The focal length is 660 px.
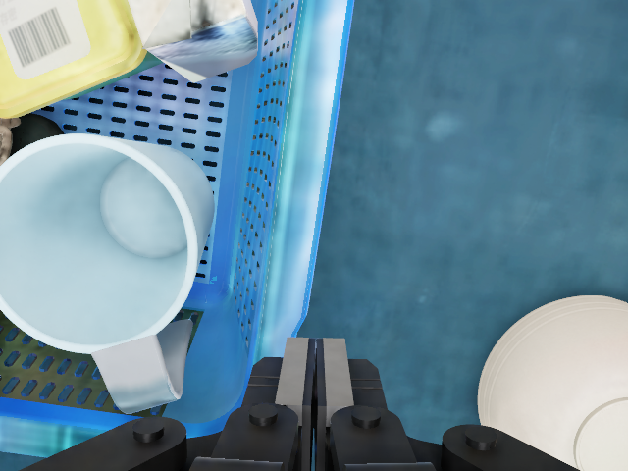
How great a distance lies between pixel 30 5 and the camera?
24.3cm

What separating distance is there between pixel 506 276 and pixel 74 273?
0.215m

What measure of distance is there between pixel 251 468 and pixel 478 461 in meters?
0.036

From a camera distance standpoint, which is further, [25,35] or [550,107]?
[550,107]

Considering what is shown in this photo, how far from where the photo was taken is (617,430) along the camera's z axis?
1.002 ft

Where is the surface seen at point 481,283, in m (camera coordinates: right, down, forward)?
(0.088, 0.025, 0.350)

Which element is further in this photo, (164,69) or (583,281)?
(583,281)

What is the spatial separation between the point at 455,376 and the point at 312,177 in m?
0.176

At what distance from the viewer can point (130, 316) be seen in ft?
0.885

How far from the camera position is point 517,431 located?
0.325m

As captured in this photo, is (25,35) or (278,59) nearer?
(25,35)

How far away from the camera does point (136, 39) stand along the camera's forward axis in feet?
0.818

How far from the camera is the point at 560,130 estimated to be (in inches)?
13.12

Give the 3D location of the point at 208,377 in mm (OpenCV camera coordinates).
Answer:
(-47, 63, 294)

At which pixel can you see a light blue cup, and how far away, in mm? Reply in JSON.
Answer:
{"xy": [93, 267], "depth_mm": 306}

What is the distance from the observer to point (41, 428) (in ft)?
0.844

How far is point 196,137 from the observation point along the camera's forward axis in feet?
1.091

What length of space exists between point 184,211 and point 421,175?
0.146 metres
